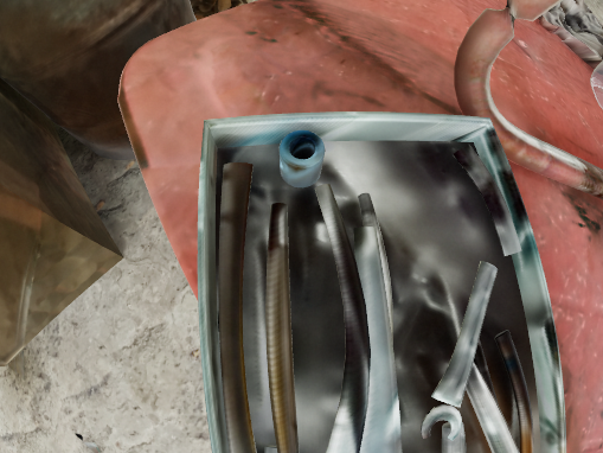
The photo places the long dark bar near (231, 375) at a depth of 0.105 meters.
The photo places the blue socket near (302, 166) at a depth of 0.127 meters.
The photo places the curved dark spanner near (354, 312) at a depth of 0.106 meters.
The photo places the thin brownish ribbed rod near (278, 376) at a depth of 0.102 meters.
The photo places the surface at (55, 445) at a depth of 0.609 meters.
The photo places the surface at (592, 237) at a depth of 0.180 meters.
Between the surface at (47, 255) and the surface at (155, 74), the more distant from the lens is the surface at (47, 255).
